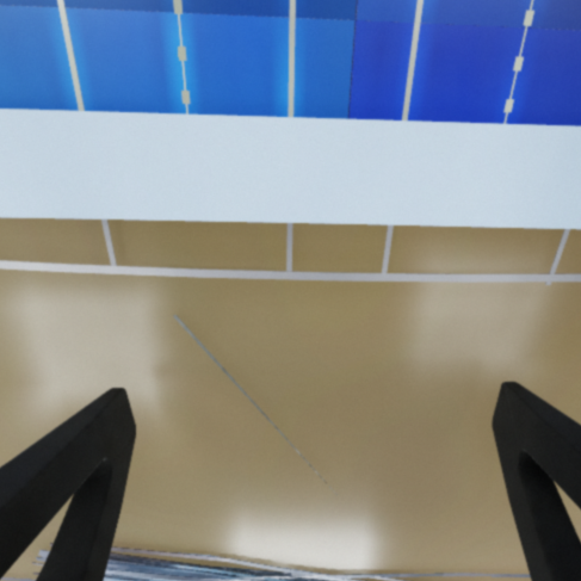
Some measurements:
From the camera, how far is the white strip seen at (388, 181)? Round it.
Its depth is about 4 in.
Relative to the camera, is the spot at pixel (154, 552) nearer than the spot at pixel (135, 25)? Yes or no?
no
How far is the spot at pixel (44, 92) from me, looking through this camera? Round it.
3 in, roughly.
